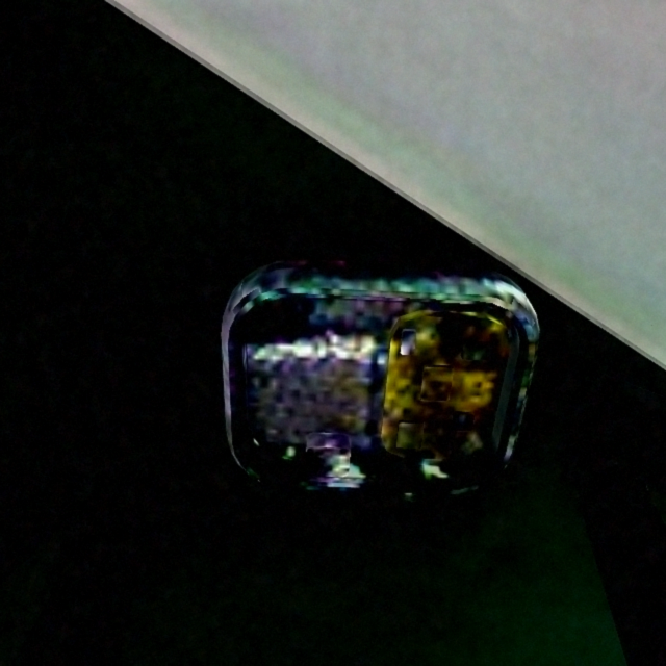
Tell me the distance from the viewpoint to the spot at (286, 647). About 5.7 in
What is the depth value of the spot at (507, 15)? About 3.0 in
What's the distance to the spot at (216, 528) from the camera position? About 5.0 in
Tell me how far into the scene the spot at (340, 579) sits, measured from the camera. About 5.3 in
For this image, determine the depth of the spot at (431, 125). About 3.3 in
